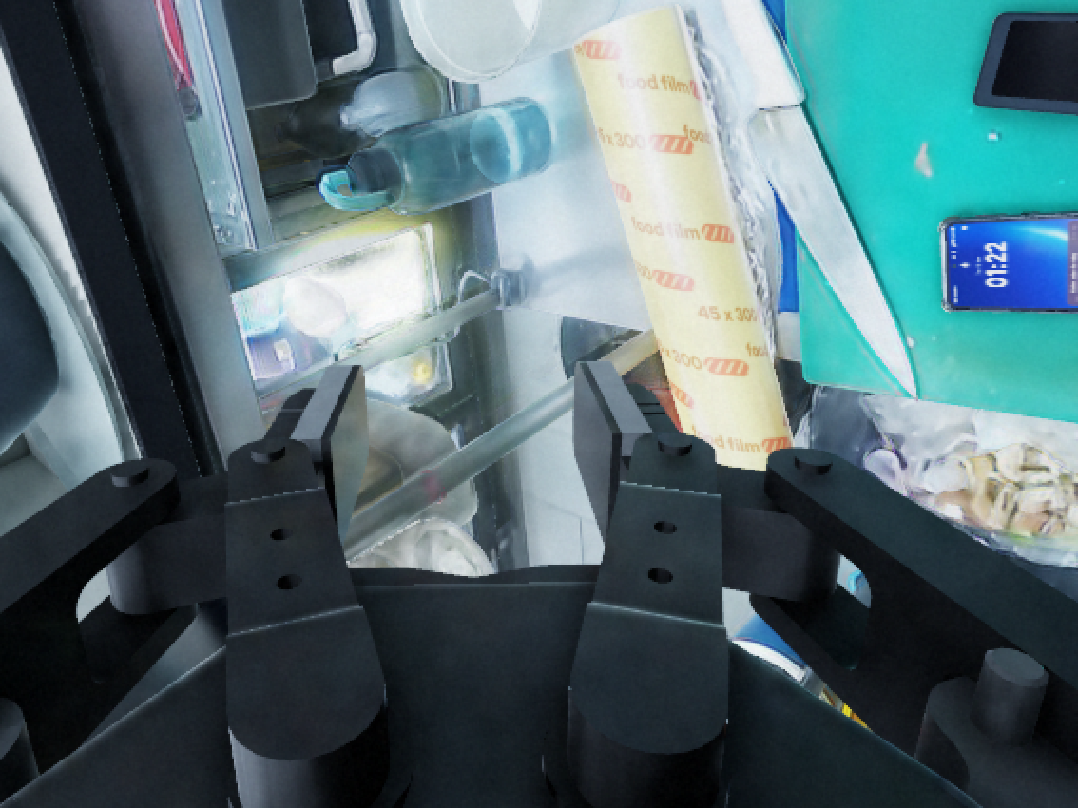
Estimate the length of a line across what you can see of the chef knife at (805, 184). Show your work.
Physical size ~ 4.9 cm
Edges: (777, 196), (830, 175)
Size in the image = sqrt((830 - 777)**2 + (196 - 175)**2) = 57 px
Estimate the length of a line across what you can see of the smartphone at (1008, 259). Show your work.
Physical size ~ 7.8 cm
Edges: (1008, 213), (1008, 311)
Size in the image = 311 - 213 = 98 px
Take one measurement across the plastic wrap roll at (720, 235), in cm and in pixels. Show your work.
Physical size ~ 13.9 cm
Edges: (633, 260), (777, 219)
Size in the image = sqrt((777 - 633)**2 + (260 - 219)**2) = 150 px
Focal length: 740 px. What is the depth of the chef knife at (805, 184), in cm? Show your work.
Depth = focal length * physical size / size in the image = 740 * 4.9 / 57 = 63.6 cm
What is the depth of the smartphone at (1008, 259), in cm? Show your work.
Depth = focal length * physical size / size in the image = 740 * 7.8 / 98 = 58.9 cm
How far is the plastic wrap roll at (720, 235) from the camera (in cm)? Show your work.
Depth = focal length * physical size / size in the image = 740 * 13.9 / 150 = 68.6 cm
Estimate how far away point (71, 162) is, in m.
0.332
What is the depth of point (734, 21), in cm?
63.6
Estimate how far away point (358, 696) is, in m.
0.057
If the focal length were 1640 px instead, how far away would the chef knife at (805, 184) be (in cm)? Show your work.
Depth = focal length * physical size / size in the image = 1640 * 4.9 / 57 = 141.0 cm
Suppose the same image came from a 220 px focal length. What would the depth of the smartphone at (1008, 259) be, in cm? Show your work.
Depth = focal length * physical size / size in the image = 220 * 7.8 / 98 = 17.5 cm
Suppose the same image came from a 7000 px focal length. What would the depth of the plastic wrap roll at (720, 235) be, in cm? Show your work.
Depth = focal length * physical size / size in the image = 7000 * 13.9 / 150 = 648.7 cm
